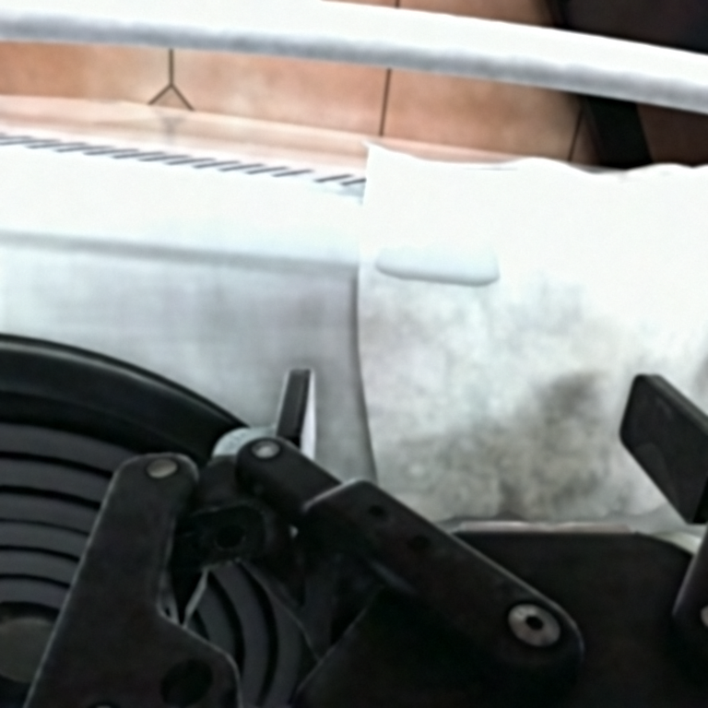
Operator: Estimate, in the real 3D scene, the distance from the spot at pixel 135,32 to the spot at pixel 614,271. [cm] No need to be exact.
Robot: Approx. 17 cm
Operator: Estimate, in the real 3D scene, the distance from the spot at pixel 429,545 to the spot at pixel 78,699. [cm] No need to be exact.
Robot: Approx. 5 cm
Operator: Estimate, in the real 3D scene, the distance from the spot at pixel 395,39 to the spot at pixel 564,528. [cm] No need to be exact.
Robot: Approx. 17 cm
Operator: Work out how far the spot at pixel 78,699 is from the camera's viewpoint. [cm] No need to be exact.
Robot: Approx. 6 cm
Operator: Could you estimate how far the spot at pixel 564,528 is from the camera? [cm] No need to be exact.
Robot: Approx. 10 cm
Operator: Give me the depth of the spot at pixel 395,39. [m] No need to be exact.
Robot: Approx. 0.20 m
